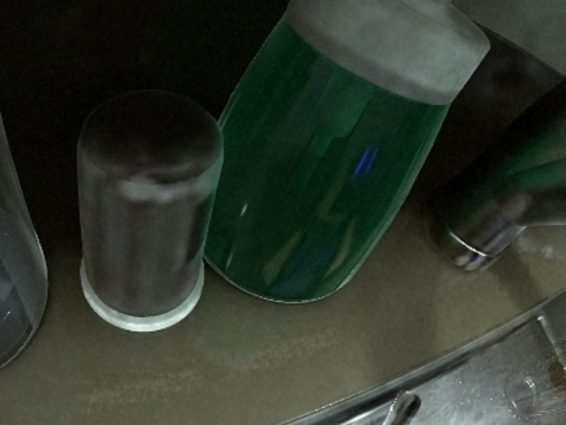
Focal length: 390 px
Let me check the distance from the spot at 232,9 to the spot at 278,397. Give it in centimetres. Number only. 15.8
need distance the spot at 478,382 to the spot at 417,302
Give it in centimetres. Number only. 30.3
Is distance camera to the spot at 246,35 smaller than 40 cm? Yes.
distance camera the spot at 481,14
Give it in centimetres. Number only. 22.2
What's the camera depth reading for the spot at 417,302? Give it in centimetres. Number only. 17.7
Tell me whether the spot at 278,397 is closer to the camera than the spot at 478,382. Yes.
